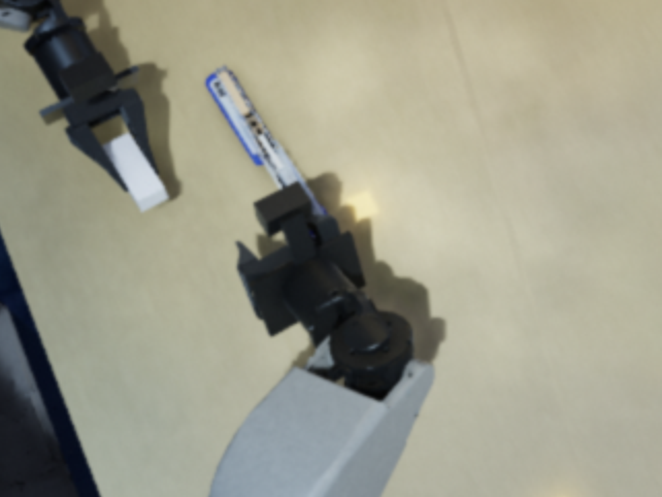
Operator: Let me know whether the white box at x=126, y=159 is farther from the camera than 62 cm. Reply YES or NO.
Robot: YES
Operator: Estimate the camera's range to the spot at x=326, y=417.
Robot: ~59.4 cm
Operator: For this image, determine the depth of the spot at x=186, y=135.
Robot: ~96.0 cm
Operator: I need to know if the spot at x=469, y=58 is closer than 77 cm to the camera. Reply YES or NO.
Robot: NO
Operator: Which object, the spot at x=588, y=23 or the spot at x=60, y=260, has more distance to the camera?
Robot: The spot at x=588, y=23
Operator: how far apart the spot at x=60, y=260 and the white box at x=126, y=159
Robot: ~13.6 cm
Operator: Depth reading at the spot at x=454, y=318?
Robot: ~90.6 cm
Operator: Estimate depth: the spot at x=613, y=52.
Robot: ~103.9 cm
